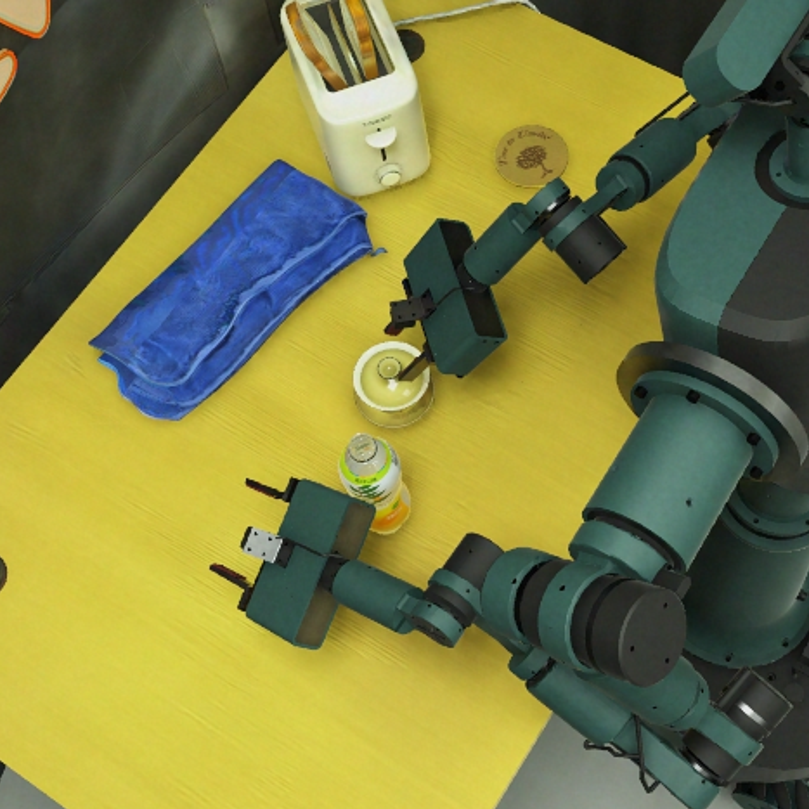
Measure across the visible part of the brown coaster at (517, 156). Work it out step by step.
True size ≈ 9.6 cm
Opposite edges: (494, 156), (567, 156)
Size in pixels = 567 − 494 = 73 px
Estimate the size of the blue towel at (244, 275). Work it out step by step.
True size ≈ 36.3 cm
Opposite edges: (117, 380), (344, 195)
Size in pixels = √((344 − 117)² + (380 − 195)²) = 293 px
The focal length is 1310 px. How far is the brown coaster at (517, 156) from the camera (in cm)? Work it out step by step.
Distance from the camera = focal length × true size ÷ size in pixels = 1310 × 9.6 ÷ 73 = 172.3 cm
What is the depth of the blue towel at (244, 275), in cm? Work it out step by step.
Distance from the camera = focal length × true size ÷ size in pixels = 1310 × 36.3 ÷ 293 = 162.3 cm
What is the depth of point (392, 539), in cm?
151.2
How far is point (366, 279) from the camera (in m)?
1.656
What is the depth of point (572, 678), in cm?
121.2
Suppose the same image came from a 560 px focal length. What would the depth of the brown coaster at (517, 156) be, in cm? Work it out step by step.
Distance from the camera = focal length × true size ÷ size in pixels = 560 × 9.6 ÷ 73 = 73.6 cm
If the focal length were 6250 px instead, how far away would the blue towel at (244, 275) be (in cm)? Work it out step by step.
Distance from the camera = focal length × true size ÷ size in pixels = 6250 × 36.3 ÷ 293 = 774.3 cm
